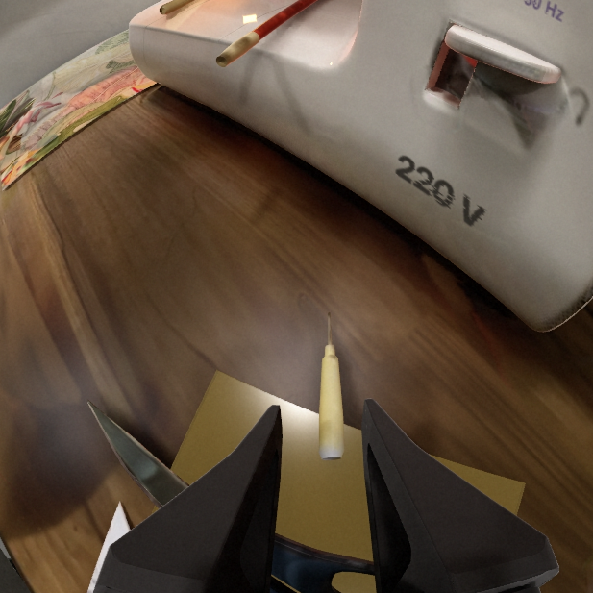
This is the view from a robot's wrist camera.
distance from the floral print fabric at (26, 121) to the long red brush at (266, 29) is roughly 36.7 cm
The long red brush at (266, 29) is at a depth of 12.7 cm.
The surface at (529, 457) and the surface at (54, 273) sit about 28.1 cm from each other.
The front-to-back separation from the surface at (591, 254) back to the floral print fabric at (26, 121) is 21.6 cm.
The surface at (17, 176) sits 24.1 cm from the camera.
